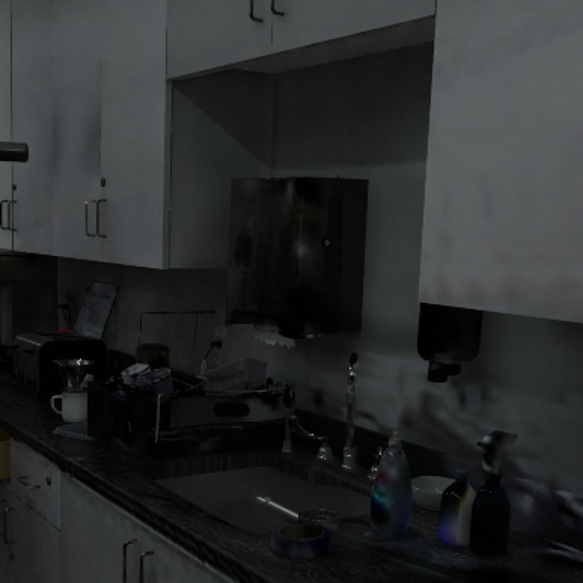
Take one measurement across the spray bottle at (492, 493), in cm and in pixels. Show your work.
Real size ≈ 22.9 cm
Opposite edges: (487, 555), (498, 429)
Size in the image = √((498 − 487)² + (555 − 429)²) = 126 px
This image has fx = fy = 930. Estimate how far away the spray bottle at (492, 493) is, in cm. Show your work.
Depth = focal length × real size ÷ size in the image = 930 × 22.9 ÷ 126 = 169.0 cm
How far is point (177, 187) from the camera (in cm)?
239.7
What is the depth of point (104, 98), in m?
2.647
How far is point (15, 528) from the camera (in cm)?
267.4
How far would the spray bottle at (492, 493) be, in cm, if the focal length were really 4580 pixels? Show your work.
Depth = focal length × real size ÷ size in the image = 4580 × 22.9 ÷ 126 = 832.4 cm
